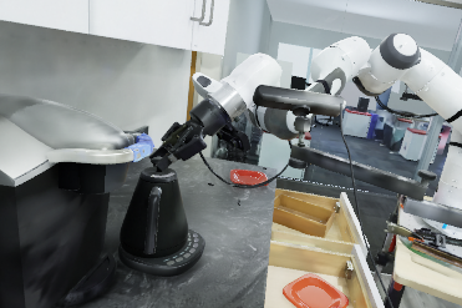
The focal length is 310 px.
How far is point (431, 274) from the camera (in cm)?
78.4
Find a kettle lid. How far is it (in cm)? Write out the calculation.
Position in the image: (157, 177)
Endpoints: (140, 172), (176, 176)
Apparent span = √((176 - 140)² + (176 - 172)²) = 36 px
Actual span ≈ 7.2 cm
Depth = focal length · actual span / apparent span = 310 · 7.2 / 36 = 62.0 cm
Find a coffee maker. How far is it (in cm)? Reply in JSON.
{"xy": [13, 167], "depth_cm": 41.2}
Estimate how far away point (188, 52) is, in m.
1.82
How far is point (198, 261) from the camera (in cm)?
71.3
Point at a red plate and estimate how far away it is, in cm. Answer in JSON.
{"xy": [320, 306], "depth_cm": 85.3}
